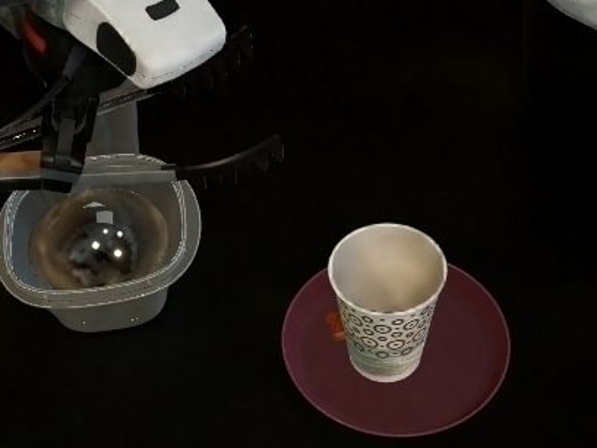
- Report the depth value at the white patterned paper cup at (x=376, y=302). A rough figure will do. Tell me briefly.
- It's 0.92 m away.
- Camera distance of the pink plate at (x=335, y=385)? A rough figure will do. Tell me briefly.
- Roughly 0.91 m.
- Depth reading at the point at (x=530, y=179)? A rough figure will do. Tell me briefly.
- That's 1.05 m.
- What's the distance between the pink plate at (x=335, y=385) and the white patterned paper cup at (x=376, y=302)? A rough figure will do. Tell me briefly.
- The distance is about 0.08 m.
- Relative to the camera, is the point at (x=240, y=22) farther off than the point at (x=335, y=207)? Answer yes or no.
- yes
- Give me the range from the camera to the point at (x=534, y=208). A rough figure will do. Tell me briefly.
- That's 1.03 m.
